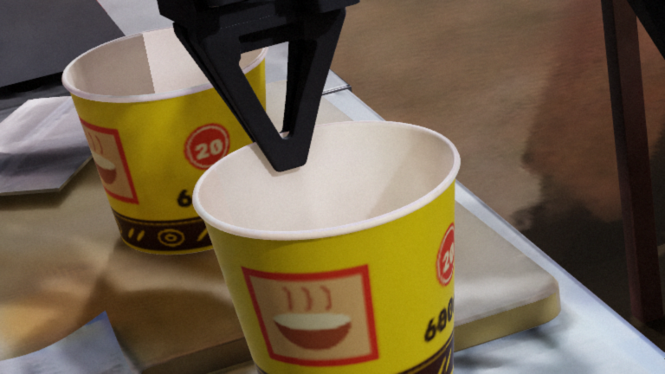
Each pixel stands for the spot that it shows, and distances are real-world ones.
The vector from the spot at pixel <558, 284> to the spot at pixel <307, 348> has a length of 206 millimetres.
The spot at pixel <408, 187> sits 848 millimetres from the camera.
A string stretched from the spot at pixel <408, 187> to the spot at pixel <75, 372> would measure 196 millimetres.
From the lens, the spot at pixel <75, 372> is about 920 millimetres away.
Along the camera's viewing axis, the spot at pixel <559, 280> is 990 millimetres out.
